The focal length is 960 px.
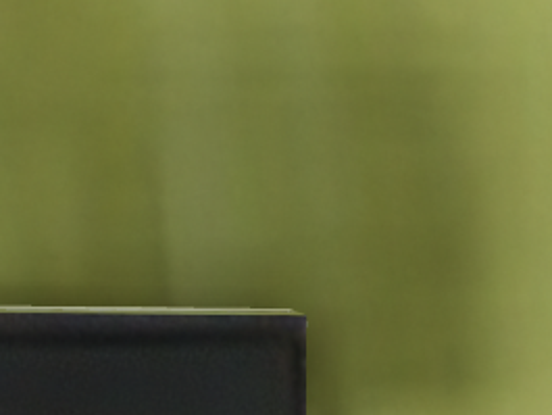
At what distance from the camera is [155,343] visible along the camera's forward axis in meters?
0.143

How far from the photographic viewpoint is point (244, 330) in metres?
0.145

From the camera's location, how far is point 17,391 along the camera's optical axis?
13.8 centimetres

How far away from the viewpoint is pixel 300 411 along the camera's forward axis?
0.147 metres

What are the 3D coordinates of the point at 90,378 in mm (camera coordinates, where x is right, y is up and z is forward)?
(-28, -26, 141)

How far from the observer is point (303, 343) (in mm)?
147

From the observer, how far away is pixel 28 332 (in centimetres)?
13.9

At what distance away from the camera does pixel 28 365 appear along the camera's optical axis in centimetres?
13.9

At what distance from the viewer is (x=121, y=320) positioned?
14.2 centimetres

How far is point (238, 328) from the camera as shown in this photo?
0.145 m
